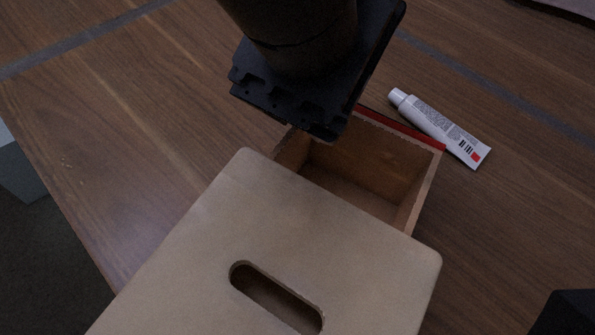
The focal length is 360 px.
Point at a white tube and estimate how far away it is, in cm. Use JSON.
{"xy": [458, 144], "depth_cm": 38.3}
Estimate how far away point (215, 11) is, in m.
0.525
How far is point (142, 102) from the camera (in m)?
0.423
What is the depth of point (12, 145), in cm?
107.4
